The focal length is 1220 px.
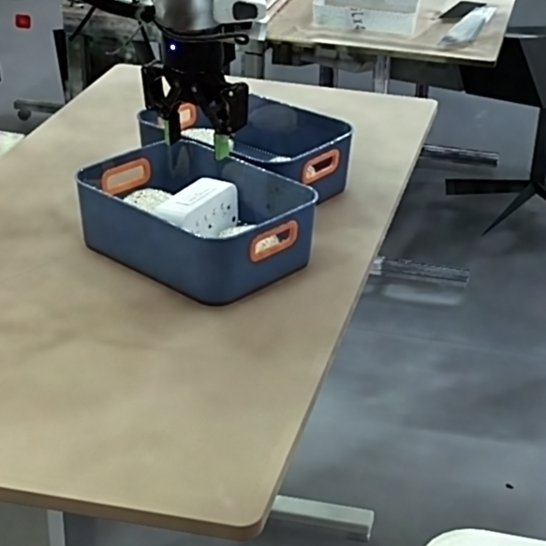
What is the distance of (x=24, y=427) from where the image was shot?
1253 mm

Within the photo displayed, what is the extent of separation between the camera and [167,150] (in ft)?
5.546

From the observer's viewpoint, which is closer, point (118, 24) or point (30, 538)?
point (30, 538)

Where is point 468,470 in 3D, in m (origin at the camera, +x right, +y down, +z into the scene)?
(0.428, 0.433, 2.647)

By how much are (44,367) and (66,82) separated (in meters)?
2.119

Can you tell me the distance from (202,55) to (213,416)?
0.436 m

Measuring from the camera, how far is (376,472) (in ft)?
8.665

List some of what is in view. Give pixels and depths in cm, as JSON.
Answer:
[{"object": "blue basket", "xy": [270, 209], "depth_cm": 161.6}]

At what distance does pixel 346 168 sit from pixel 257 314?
0.381 m

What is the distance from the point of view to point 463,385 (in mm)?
2951

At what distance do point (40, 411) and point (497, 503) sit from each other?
149.3cm

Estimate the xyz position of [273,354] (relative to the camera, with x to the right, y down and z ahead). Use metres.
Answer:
(0.001, 0.092, 1.381)

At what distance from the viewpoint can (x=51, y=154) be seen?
188.2 cm

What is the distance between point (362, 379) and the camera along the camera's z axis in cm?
297.1

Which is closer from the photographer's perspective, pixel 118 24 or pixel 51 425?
pixel 51 425

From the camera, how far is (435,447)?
8.936 ft

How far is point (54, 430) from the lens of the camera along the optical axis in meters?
1.249
